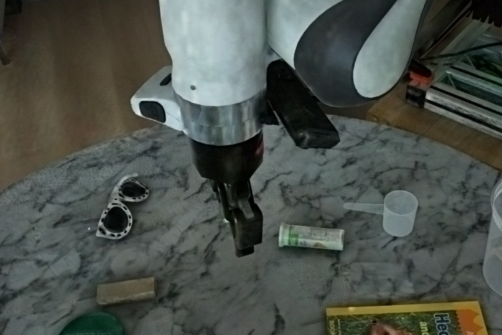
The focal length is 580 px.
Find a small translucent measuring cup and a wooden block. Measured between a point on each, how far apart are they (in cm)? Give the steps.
Small translucent measuring cup: at (402, 224), depth ≈ 79.5 cm
Wooden block: at (104, 296), depth ≈ 74.3 cm
Difference in the image plane ≈ 40.2 cm
Depth difference = 79.5 − 74.3 = 5.2 cm
Distance = √(difference in the image plane² + depth difference²) = √(40.2² + 5.2²) = 40.5 cm
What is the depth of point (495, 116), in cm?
97.9
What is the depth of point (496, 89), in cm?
102.9
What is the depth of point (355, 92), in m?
0.459
